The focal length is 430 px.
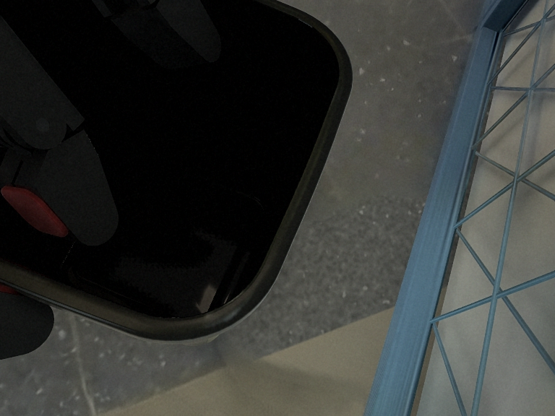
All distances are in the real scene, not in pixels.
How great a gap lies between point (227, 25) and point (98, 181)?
15.2 centimetres

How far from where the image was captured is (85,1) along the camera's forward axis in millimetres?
304

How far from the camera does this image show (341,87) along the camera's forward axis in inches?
9.99

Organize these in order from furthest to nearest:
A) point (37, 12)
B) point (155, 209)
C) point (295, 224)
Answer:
point (155, 209) > point (37, 12) > point (295, 224)

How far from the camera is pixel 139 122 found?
1.412ft

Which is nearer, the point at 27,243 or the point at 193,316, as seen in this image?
the point at 193,316

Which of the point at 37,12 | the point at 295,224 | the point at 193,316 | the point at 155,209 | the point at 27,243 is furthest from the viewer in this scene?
the point at 155,209

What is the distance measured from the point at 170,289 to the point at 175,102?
178 mm

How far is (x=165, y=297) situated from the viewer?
413mm

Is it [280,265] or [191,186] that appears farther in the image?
[191,186]

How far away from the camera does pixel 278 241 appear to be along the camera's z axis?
0.683ft

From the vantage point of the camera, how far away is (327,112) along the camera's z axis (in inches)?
9.68

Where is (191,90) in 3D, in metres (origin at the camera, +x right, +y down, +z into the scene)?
(-0.073, -0.100, 0.366)

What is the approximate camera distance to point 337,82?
0.26 m

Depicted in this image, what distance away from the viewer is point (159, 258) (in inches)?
16.84

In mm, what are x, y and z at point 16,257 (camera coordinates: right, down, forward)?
(-202, 38, 331)

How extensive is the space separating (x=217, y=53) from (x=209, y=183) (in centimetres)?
20.9

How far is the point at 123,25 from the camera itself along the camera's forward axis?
0.26m

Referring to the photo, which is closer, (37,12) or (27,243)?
(37,12)

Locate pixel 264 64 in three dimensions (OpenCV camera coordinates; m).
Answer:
(-0.010, -0.105, 0.314)

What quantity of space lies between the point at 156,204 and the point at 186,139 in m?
0.08

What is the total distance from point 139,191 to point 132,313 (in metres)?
0.29

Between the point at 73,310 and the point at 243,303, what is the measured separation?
73mm
